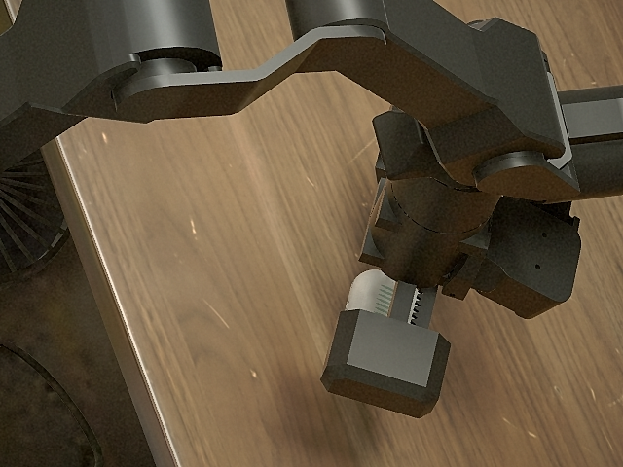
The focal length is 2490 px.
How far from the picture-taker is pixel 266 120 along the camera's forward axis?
1470mm

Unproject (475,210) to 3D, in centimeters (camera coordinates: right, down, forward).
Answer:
(8.3, -1.2, 126.2)

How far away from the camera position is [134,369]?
54.42 inches

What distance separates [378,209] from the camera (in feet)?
4.32

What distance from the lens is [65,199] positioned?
141.2 cm

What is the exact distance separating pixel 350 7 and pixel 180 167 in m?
0.42

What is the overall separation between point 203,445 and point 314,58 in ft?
1.29

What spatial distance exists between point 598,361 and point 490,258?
0.731ft

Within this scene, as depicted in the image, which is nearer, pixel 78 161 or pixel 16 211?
pixel 78 161

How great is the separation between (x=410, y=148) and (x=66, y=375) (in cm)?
114.9

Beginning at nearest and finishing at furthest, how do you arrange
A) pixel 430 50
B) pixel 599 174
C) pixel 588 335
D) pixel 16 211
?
pixel 430 50, pixel 599 174, pixel 588 335, pixel 16 211

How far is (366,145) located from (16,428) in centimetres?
88.1

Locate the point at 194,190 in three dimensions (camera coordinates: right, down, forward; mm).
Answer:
(-67, -25, 1432)

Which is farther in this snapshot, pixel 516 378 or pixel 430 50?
pixel 516 378

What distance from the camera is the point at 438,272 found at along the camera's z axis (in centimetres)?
132.3

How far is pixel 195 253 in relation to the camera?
1.42 meters

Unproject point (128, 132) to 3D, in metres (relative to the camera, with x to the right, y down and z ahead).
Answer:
(-0.105, -0.058, 1.427)

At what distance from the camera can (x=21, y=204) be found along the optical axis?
2.27 m

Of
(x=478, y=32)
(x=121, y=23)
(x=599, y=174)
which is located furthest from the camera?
(x=599, y=174)

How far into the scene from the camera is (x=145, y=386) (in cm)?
137.5

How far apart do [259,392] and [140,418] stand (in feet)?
0.23

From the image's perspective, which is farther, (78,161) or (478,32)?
(78,161)

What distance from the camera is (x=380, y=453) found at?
4.660ft
